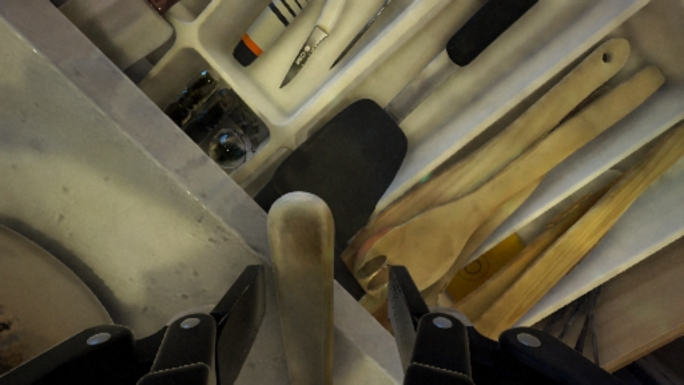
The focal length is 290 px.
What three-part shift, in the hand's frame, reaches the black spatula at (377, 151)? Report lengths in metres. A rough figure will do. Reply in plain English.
It needs 0.04 m right, 0.06 m up and 0.13 m forward.

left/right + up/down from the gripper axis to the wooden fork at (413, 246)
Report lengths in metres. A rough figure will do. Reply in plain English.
The sideways and vertical offset from the gripper's axis to the wooden fork at (413, 246) is 0.07 m right and 0.02 m down.

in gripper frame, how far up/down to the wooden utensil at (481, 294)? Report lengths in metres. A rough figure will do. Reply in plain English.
The up/down offset of the wooden utensil at (481, 294) from the tool axis, in the end effector's frame, is 0.07 m down.

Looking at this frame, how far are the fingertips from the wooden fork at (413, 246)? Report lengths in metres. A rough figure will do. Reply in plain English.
approx 0.14 m

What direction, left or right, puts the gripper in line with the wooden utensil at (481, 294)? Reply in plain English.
For the wooden utensil at (481, 294), it's right.

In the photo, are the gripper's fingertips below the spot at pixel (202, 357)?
No.

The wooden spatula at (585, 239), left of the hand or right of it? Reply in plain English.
Confirmed: right.

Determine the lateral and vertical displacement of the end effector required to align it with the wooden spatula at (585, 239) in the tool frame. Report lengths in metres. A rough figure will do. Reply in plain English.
The sideways and vertical offset from the gripper's axis to the wooden spatula at (585, 239) is 0.23 m right and 0.02 m down.

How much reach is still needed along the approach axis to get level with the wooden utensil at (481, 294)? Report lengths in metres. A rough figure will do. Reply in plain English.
Approximately 0.14 m.

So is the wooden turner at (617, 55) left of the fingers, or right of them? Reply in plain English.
From what I can see, right.

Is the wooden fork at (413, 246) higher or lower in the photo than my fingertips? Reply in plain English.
The wooden fork at (413, 246) is higher in the photo.

